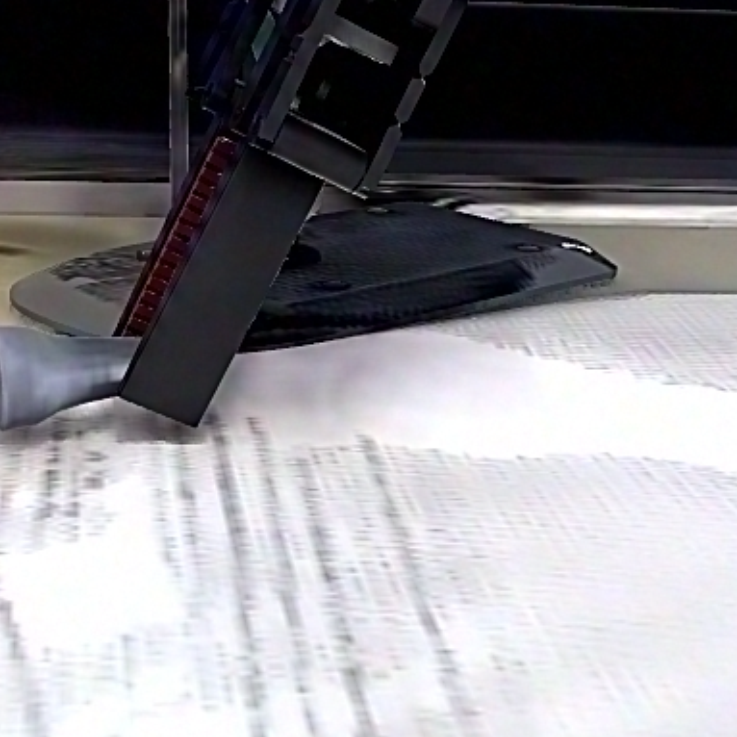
- what depth is the grey power plug at 85,366 at
I need it in millimetres.
= 460
- How far is the spot at 418,210 from where the picture was taken? I need it in millimetres.
= 732
- Quick one: the spot at 584,174 or the spot at 85,401, which is farther out from the camera?
= spot at 584,174
- need distance the grey power plug at 85,366 to the spot at 116,520
I need it in millimetres.
= 58
